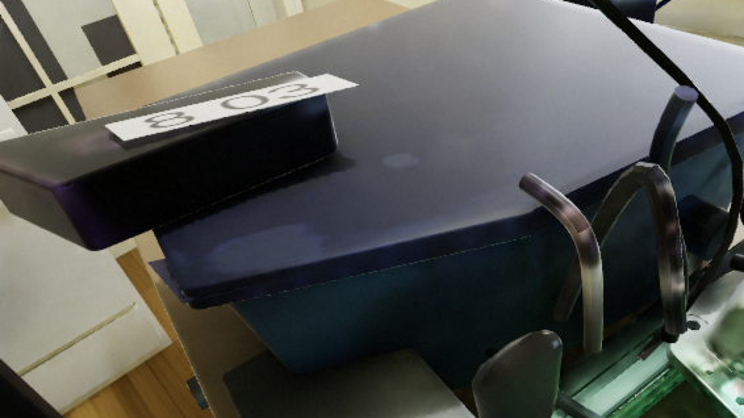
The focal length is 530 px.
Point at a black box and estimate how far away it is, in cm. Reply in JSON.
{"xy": [76, 178], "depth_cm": 27.2}
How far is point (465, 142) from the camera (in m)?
0.329
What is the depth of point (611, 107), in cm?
33.7
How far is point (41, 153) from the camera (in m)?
0.300
